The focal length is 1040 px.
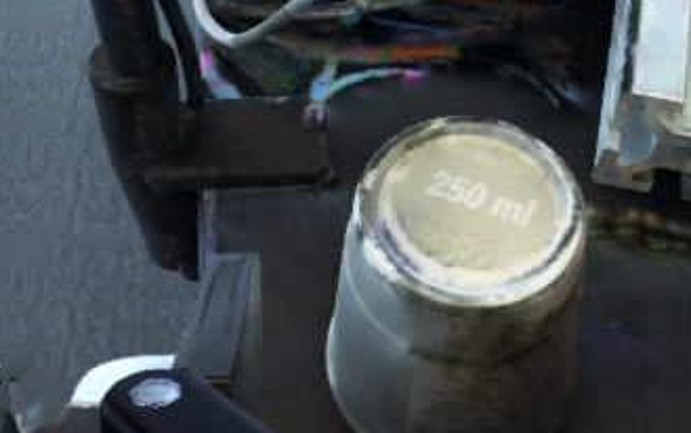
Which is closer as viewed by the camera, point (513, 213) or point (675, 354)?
point (513, 213)

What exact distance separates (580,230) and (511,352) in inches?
1.13

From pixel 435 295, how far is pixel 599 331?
0.305 ft

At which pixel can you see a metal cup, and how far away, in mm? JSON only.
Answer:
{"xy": [454, 352], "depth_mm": 213}

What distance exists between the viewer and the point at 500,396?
227 millimetres

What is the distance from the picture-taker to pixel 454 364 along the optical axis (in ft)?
0.705

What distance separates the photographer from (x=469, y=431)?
238 millimetres

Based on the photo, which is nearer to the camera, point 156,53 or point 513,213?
point 513,213

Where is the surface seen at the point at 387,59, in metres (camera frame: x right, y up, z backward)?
(0.014, 0.050, -0.331)

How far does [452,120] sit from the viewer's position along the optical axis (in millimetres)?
225

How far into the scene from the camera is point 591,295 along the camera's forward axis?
28.5cm

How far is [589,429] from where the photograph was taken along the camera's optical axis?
26.4 centimetres

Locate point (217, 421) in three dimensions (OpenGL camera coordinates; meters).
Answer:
(-0.013, -0.021, -0.106)

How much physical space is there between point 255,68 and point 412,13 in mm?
56

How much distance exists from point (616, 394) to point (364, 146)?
102mm

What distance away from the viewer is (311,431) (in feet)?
0.870

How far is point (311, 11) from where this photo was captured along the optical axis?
0.321 m

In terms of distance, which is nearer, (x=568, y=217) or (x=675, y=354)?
(x=568, y=217)
